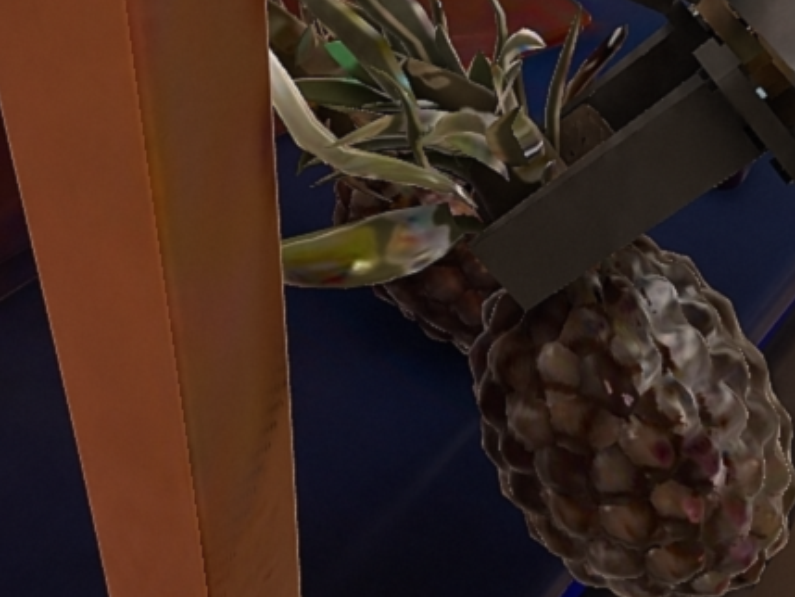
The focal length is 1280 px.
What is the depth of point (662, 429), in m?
0.363
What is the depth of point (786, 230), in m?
0.629
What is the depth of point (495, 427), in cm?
39.3
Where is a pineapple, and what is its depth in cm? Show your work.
Pixel: (638, 371)
Edge pixels: (500, 485), (769, 381)
Size in pixels = sqrt((769 - 500)**2 + (485 - 381)**2) = 288 px
Physical size ~ 8.7 cm
Depth = focal length * physical size / size in pixels = 1280 * 8.7 / 288 = 38.7 cm
